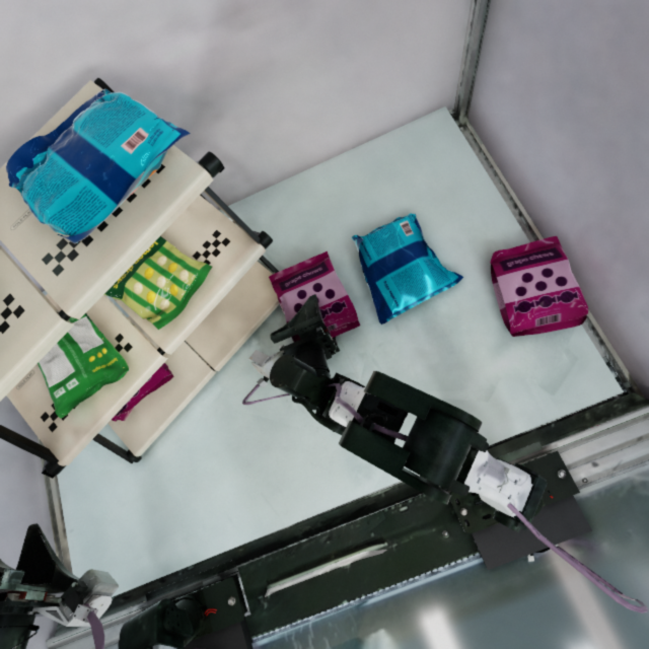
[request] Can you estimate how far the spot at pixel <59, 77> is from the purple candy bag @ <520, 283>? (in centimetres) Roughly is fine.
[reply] approximately 82 cm
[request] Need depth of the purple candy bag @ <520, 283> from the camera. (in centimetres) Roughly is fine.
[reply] approximately 77 cm
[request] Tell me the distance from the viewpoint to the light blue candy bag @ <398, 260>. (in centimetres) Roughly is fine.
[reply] approximately 84 cm
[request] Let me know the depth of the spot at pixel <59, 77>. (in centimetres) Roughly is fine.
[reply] approximately 62 cm
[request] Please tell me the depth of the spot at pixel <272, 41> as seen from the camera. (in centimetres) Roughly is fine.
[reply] approximately 69 cm
